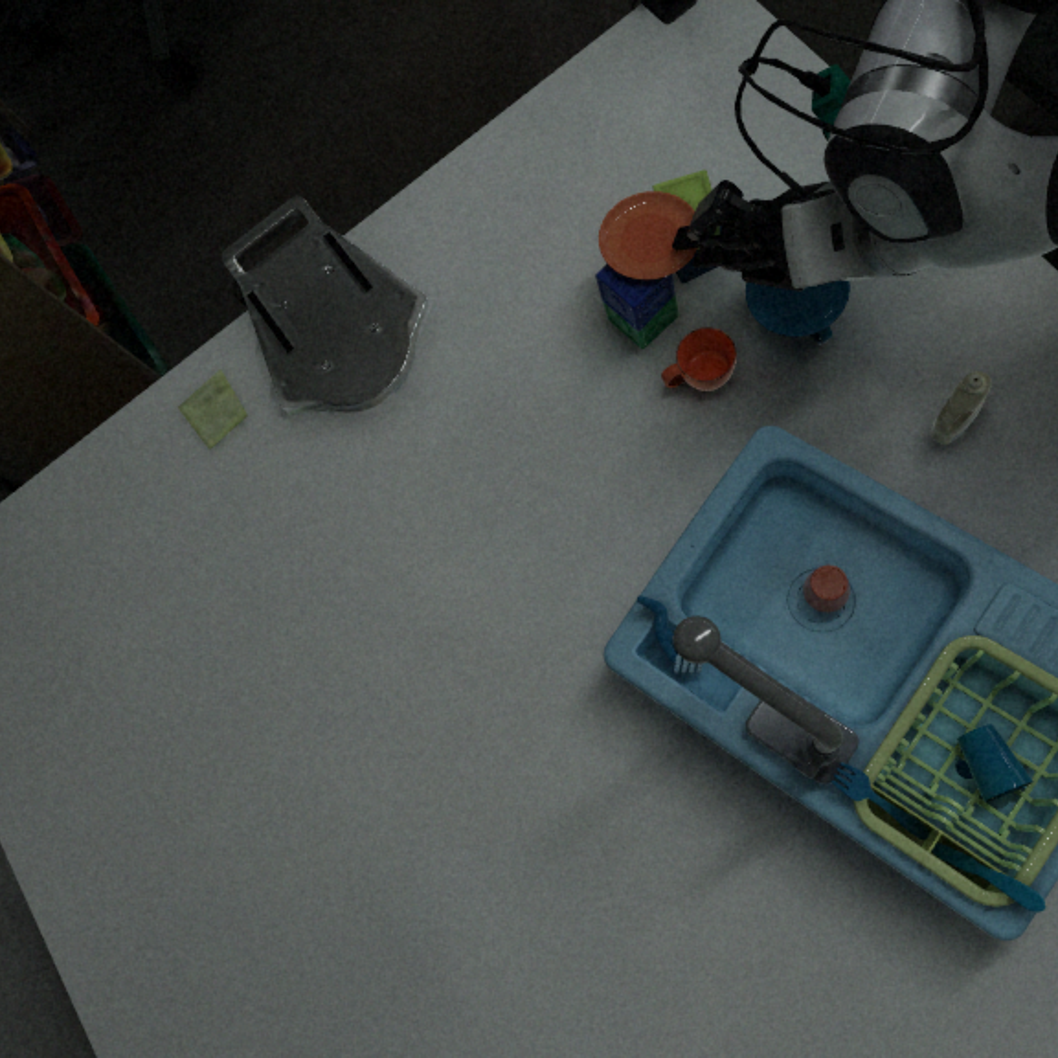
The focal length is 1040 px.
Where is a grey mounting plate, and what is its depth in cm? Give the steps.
Location: (324, 335)
Endpoints: (270, 372), (365, 251)
Apparent span = sqrt((365 - 270)^2 + (372 - 251)^2) = 154 px
Real span: about 17.4 cm
Distance = focal length * real span / apparent span = 1040 * 17.4 / 154 = 117.5 cm
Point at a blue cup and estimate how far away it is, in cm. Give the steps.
Location: (992, 761)
Endpoints: (980, 727), (1009, 793)
Apparent span = sqrt((1009 - 980)^2 + (793 - 727)^2) = 72 px
Real span: about 5.5 cm
Distance = focal length * real span / apparent span = 1040 * 5.5 / 72 = 79.4 cm
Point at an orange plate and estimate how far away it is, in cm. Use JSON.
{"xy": [641, 250], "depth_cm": 99.8}
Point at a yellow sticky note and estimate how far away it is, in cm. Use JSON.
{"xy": [215, 417], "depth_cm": 118.4}
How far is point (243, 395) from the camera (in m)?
1.19
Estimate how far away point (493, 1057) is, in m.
0.94
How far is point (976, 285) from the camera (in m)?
1.03
